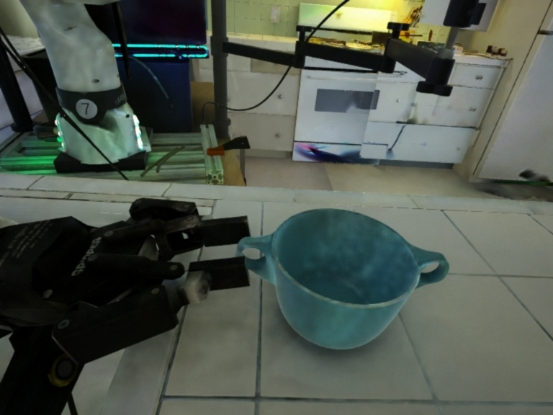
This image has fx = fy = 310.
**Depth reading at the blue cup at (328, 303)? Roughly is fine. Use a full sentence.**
The blue cup at (328, 303) sits 7 inches from the camera.

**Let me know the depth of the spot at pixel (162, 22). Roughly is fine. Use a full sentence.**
The spot at pixel (162, 22) lies at roughly 34 inches from the camera.

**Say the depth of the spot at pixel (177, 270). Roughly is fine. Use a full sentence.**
The distance from the camera to the spot at pixel (177, 270) comes out to 7 inches.

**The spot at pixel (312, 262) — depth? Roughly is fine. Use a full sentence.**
The distance from the camera to the spot at pixel (312, 262) comes out to 10 inches.

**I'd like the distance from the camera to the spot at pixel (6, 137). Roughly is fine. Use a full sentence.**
The z-distance from the camera to the spot at pixel (6, 137) is 42 inches.

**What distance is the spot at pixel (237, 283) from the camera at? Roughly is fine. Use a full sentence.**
In this image, the depth of the spot at pixel (237, 283) is roughly 8 inches.

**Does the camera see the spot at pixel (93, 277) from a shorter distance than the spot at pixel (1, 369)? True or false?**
true

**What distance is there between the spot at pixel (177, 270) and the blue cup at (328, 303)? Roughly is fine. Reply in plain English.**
Straight-line distance, the spot at pixel (177, 270) to the blue cup at (328, 303): 4 inches.

